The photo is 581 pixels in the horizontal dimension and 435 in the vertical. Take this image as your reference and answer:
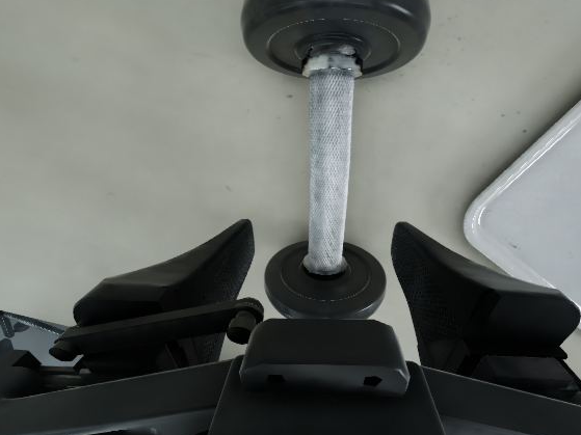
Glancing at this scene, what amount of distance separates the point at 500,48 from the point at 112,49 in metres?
0.276

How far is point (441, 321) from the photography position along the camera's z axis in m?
0.071

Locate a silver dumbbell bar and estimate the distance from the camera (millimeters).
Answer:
(329, 100), 120 millimeters

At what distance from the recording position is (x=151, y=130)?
205 mm

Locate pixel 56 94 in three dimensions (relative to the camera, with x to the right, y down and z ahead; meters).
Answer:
(-0.181, -0.098, 0.207)

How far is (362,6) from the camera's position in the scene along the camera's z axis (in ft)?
0.261

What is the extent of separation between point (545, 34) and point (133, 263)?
0.395 metres

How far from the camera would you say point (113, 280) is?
68mm

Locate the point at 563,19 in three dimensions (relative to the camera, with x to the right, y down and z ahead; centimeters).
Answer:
(17.9, -12.9, 12.9)

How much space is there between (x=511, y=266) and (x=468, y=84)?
160mm

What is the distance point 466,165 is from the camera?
17.2 cm

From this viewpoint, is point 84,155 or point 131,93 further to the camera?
point 84,155

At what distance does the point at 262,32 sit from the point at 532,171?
0.713ft

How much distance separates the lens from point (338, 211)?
145 millimetres

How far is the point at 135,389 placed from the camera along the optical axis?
45mm

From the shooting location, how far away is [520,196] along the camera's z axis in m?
0.170

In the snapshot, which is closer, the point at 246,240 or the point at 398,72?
the point at 246,240

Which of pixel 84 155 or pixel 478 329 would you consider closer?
pixel 478 329
